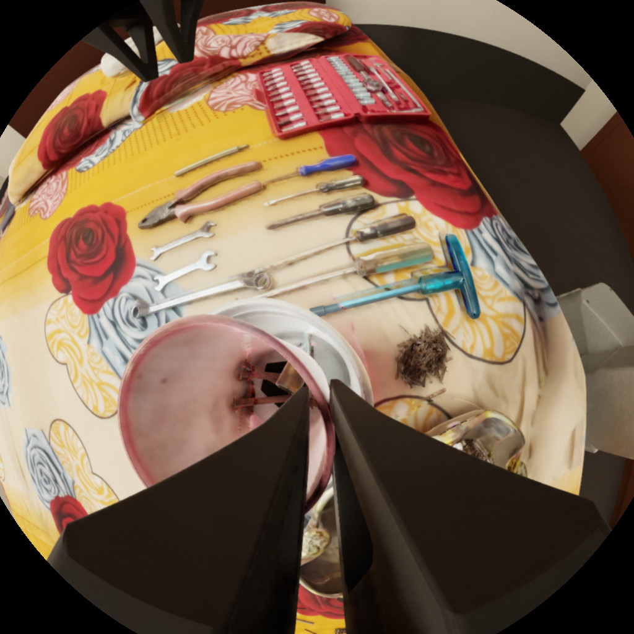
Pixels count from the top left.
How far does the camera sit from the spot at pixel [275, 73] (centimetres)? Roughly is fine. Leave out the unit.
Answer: 31
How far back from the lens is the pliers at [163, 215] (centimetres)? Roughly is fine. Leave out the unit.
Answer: 30
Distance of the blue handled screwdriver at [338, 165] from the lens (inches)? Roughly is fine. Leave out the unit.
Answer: 11
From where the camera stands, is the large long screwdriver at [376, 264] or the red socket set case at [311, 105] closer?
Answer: large long screwdriver
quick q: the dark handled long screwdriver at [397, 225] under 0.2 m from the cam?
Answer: No.
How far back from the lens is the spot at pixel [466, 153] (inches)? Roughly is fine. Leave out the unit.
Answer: 34
